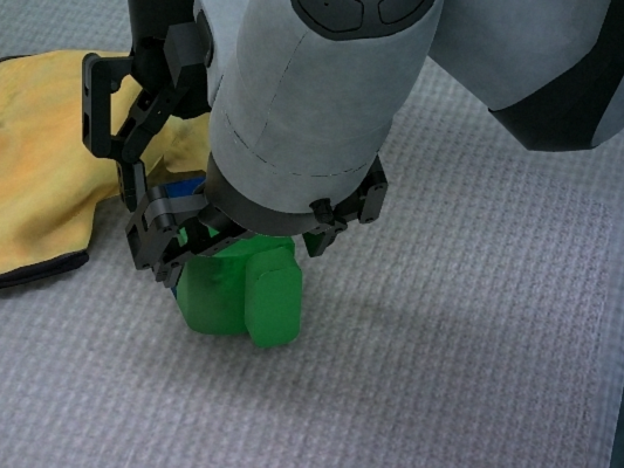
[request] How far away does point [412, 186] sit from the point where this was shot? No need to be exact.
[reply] About 125 cm from the camera.
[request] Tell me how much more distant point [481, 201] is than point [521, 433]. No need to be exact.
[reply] by 17 cm
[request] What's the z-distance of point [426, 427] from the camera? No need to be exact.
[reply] Estimated at 107 cm.
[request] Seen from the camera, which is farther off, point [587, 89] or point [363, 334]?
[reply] Point [363, 334] is more distant.
